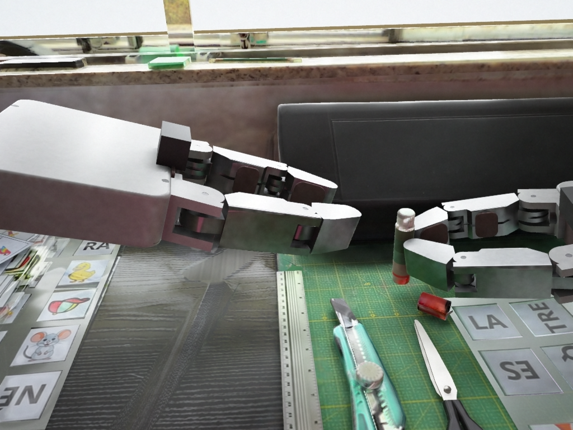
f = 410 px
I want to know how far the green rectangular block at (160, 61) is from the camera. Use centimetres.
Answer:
59.6 cm
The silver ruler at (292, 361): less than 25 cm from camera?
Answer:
No
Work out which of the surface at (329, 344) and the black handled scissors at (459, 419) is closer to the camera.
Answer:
The black handled scissors at (459, 419)
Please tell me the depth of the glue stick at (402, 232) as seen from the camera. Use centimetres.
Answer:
41.9 cm
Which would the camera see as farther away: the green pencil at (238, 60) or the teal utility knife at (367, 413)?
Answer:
The green pencil
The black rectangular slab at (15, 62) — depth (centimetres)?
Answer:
59.5 cm
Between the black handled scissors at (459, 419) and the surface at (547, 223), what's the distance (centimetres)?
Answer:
23.3 cm
